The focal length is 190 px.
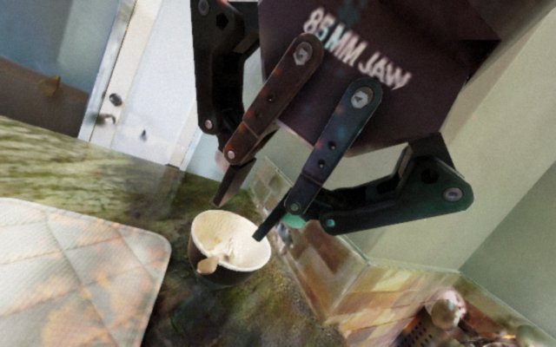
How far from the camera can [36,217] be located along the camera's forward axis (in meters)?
0.212

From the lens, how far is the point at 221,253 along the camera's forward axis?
0.988 feet

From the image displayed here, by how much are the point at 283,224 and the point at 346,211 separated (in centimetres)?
35.5

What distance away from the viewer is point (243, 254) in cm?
30.3

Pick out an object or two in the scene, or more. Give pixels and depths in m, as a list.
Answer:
- spoon (205, 266): 0.153 m

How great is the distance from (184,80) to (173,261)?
1.501 metres

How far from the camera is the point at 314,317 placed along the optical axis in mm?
300

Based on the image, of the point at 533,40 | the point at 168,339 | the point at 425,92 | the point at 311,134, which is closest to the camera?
the point at 425,92

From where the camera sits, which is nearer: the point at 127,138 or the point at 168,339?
the point at 168,339

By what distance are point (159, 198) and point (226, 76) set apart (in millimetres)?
351

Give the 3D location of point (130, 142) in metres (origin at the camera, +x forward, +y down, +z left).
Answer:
(1.440, -0.229, 1.092)

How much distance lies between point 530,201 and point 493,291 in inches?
10.04

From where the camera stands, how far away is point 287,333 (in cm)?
25.3

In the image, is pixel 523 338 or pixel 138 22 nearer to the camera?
pixel 523 338

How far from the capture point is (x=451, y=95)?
0.061m

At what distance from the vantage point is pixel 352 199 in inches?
4.29

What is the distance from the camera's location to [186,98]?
1.466 m

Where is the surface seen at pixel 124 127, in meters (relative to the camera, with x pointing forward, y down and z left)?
(1.386, -0.332, 1.094)
